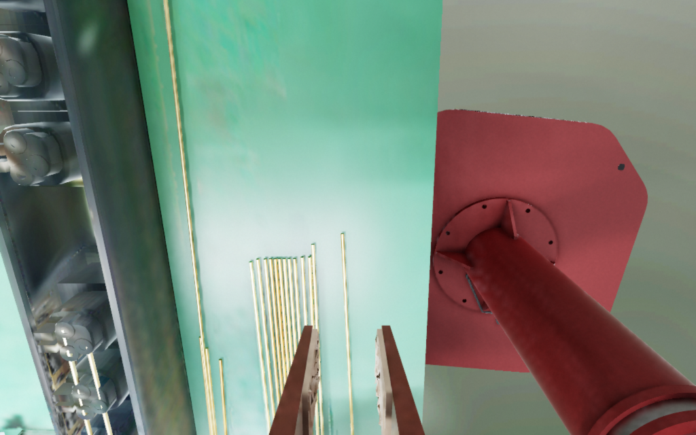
Q: Say which is more distant from the camera: the long brass rod at x=195, y=277 or the spot at x=470, y=355.
A: spot at x=470, y=355
Q: Of the two, the spot at x=141, y=254 and the spot at x=95, y=158, which one is farther back?
A: spot at x=141, y=254
Q: Of the two, the spot at x=518, y=276 and the spot at x=112, y=239, which one is farther back?
A: spot at x=518, y=276
Q: Between the long brass rod at x=195, y=277 and the spot at x=95, y=158, how far is it? Use centimeters. Just the number.
A: 10.8
Q: does the spot at x=52, y=250 sit further than 12 centimeters away from the lens
A: Yes.
